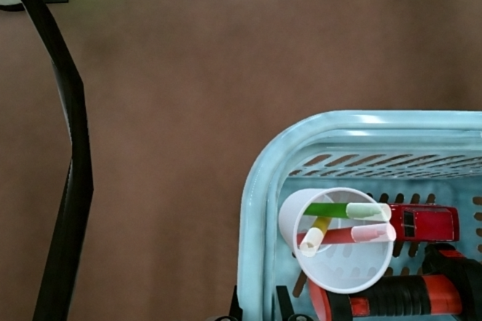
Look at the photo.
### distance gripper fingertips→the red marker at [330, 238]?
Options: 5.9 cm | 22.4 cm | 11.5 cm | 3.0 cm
11.5 cm

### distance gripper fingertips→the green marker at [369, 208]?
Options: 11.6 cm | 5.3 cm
11.6 cm

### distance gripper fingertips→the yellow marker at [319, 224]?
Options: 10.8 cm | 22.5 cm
10.8 cm

